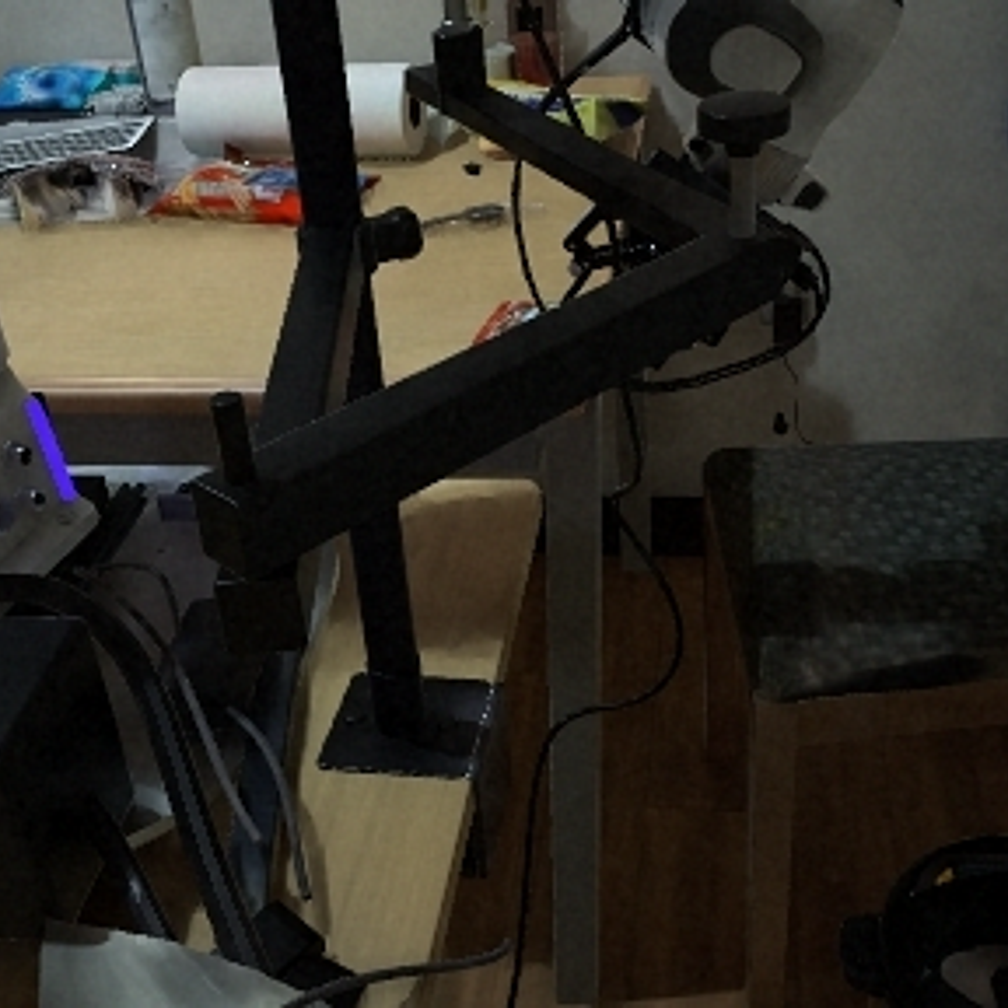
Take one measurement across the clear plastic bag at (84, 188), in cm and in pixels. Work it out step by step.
Real span ≈ 15.1 cm
Endpoints: (17, 196), (156, 180)
Span in the image = √((156 - 17)² + (196 - 180)²) = 140 px
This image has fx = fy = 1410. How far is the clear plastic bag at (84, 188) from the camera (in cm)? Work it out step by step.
Distance from the camera = focal length × real span / span in the image = 1410 × 15.1 / 140 = 152.1 cm
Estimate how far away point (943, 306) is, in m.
1.986
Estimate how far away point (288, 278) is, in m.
1.379
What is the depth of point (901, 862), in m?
1.691
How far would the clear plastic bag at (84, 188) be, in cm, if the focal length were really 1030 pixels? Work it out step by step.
Distance from the camera = focal length × real span / span in the image = 1030 × 15.1 / 140 = 111.1 cm
